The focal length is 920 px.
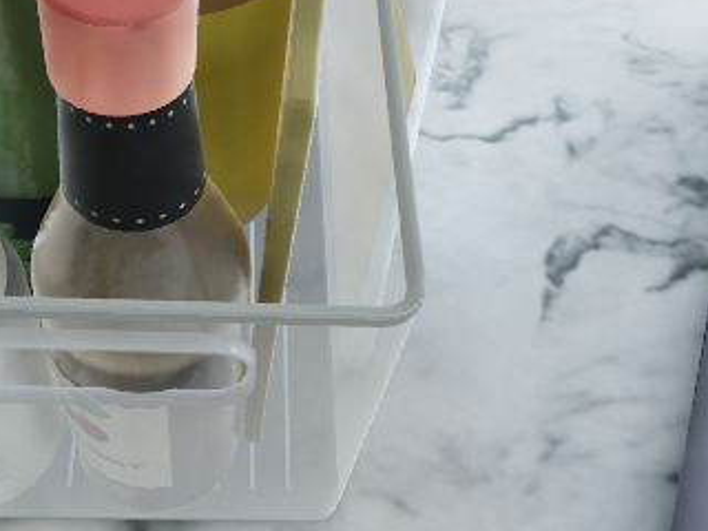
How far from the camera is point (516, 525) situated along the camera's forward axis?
288mm

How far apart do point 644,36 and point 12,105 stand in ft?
1.034

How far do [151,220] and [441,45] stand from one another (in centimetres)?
26.6

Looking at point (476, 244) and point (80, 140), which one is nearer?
point (80, 140)

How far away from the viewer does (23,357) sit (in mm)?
221

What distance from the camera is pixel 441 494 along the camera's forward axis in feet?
0.950

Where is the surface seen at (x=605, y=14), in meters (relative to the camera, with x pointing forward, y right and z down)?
(0.434, 0.116, -0.116)

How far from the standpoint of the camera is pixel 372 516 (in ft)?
0.926

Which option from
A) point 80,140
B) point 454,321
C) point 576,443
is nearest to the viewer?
point 80,140

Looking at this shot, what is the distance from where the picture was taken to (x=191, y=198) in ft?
0.564

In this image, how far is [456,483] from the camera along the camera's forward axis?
29.3 cm

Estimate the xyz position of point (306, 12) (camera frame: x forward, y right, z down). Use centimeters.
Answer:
(17.5, -0.9, -4.8)

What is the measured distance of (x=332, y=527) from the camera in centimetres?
27.9

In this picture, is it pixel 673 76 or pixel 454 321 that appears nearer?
pixel 454 321

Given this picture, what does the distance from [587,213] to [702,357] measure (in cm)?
7.0

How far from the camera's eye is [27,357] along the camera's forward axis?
0.224 m

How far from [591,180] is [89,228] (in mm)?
250
